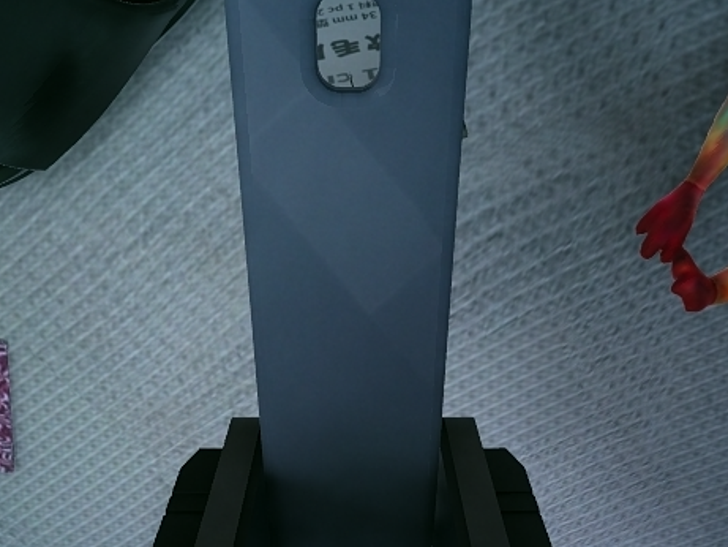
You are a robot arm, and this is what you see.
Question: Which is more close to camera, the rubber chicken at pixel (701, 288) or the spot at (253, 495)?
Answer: spot at (253, 495)

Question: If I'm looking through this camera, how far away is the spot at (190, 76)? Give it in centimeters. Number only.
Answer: 30.4

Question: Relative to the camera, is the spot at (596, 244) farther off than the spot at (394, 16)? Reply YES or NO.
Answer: YES

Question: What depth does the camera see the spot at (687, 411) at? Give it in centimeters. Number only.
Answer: 37.1

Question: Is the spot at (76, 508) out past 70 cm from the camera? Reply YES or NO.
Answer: NO

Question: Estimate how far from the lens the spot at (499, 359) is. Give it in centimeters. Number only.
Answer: 36.1

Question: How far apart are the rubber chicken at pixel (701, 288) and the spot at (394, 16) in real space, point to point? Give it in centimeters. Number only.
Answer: 21.2

